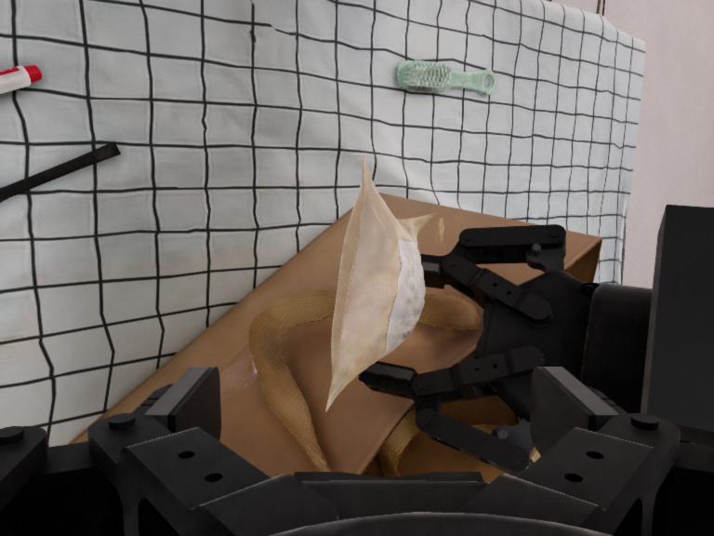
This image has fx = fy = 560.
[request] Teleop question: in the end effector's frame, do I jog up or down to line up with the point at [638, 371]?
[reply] Down.
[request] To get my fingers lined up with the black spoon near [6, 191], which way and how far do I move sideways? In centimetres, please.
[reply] 26.7 cm to the left.
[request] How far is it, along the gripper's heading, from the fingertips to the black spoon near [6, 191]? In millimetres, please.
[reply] 271 mm.
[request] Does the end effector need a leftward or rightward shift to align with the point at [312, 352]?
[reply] Left.
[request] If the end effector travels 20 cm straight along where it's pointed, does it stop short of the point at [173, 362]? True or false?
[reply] True.
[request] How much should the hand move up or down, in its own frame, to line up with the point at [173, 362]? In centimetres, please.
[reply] 9.5 cm down.
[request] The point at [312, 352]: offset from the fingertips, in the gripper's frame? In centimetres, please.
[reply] 4.0 cm to the left; 6.6 cm down; 27.6 cm forward.
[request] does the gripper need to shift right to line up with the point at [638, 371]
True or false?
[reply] True.
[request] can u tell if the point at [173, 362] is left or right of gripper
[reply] Left.
